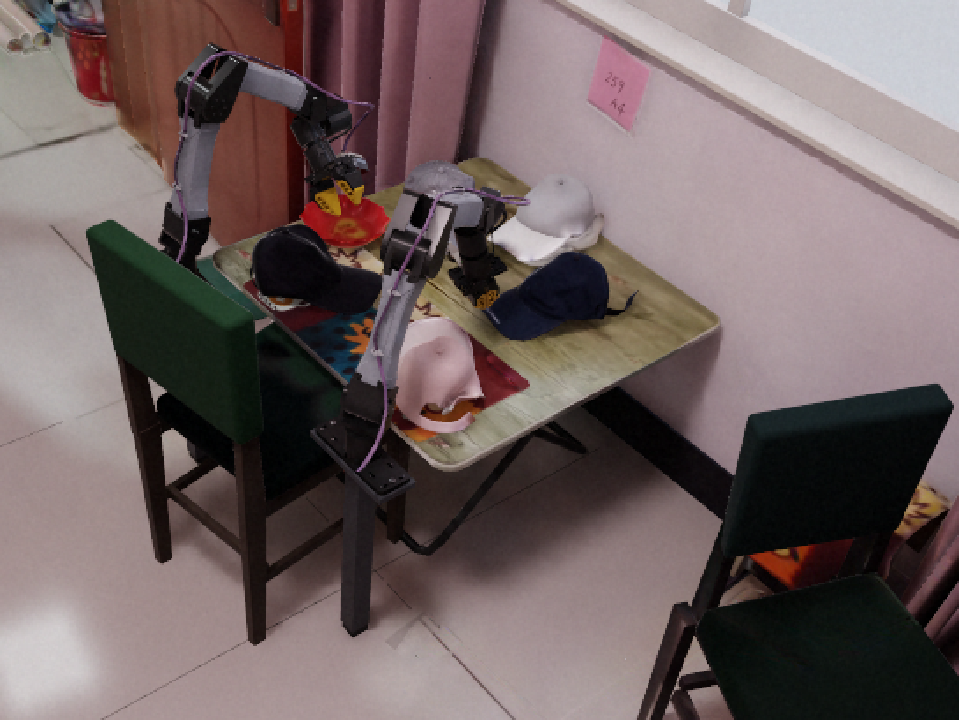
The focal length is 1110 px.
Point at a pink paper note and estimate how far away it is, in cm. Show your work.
Position in the image: (620, 87)
Edges: (606, 115), (628, 51)
Size in the image = √((628 − 606)² + (115 − 51)²) = 68 px
Physical size ≈ 14.6 cm
Depth = focal length × physical size / size in the image = 1110 × 14.6 / 68 = 238.3 cm
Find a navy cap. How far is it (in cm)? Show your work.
Position in the image: (567, 279)
Edges: (549, 262), (565, 320)
Size in the image = √((565 − 549)² + (320 − 262)²) = 60 px
Physical size ≈ 12.8 cm
Depth = focal length × physical size / size in the image = 1110 × 12.8 / 60 = 236.8 cm
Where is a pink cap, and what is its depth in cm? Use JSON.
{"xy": [442, 367], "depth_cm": 202.4}
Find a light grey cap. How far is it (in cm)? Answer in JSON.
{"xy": [555, 194], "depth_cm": 245.9}
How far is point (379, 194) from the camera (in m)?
2.605
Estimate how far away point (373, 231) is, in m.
2.486
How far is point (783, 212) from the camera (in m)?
2.174
